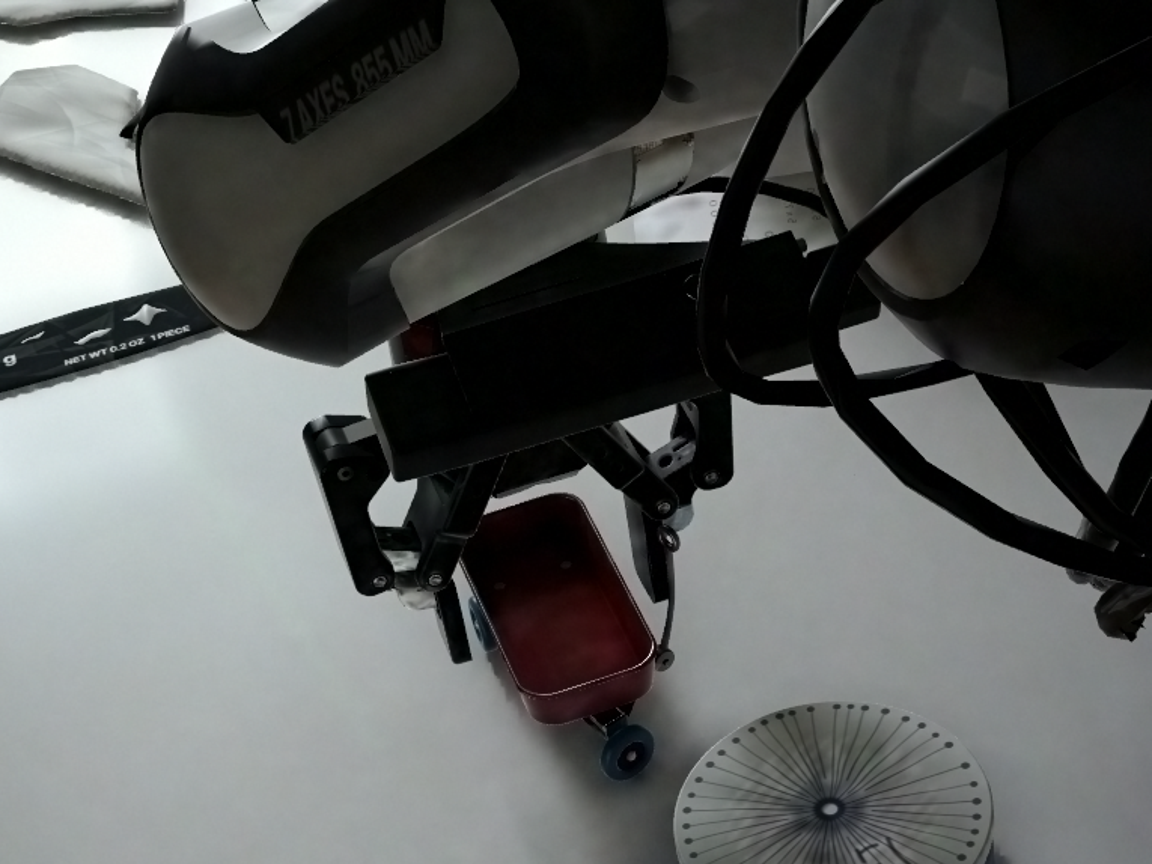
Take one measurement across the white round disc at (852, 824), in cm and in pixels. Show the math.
True span ~ 10.2 cm
Endpoints: (673, 824), (993, 824)
Span in pixels = 993 - 673 = 320 px
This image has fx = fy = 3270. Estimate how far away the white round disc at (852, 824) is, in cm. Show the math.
Distance from the camera = focal length * true span / span in pixels = 3270 * 10.2 / 320 = 104.2 cm
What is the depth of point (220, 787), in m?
1.155
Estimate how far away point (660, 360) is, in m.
0.964
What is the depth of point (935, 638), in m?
1.147
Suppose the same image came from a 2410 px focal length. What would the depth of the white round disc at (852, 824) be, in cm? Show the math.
Distance from the camera = focal length * true span / span in pixels = 2410 * 10.2 / 320 = 76.8 cm
